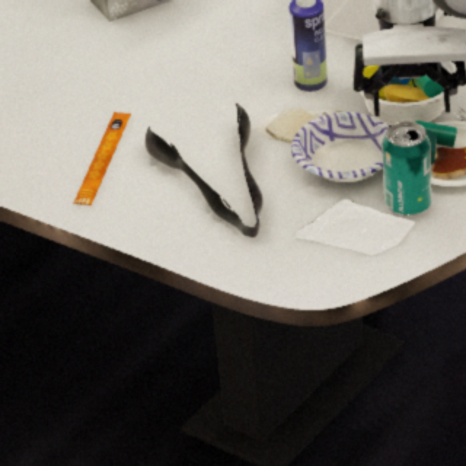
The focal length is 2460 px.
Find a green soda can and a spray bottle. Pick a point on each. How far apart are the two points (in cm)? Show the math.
Green soda can: pixel (399, 158), depth ~ 329.6 cm
Spray bottle: pixel (315, 42), depth ~ 354.8 cm
Gap in the image plane ~ 21.0 cm
Depth gap = 354.8 - 329.6 = 25.2 cm
Distance = sqrt(gap in the image plane**2 + depth gap**2) = sqrt(21.0**2 + 25.2**2) = 32.8 cm
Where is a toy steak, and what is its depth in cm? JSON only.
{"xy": [456, 163], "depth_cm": 342.7}
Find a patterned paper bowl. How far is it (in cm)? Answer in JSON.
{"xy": [340, 134], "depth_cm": 349.6}
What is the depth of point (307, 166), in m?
3.399
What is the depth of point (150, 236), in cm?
335.1
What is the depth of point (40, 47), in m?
3.719
